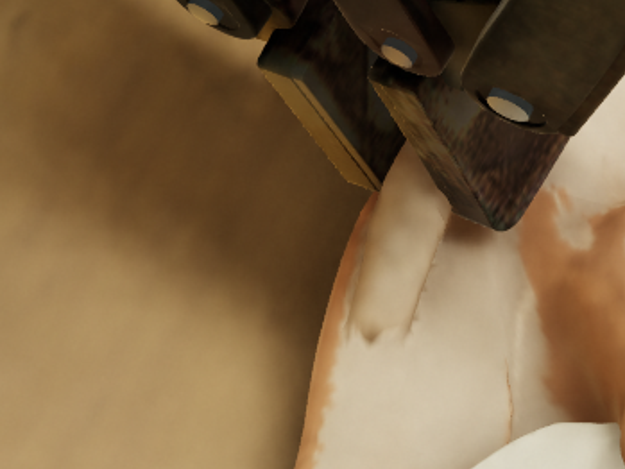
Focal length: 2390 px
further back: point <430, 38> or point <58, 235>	Point <58, 235>.
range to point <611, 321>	11.8 inches.
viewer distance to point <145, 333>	13.2 inches.
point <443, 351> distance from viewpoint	12.1 inches.
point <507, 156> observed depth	11.7 inches.
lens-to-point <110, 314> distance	13.2 inches.
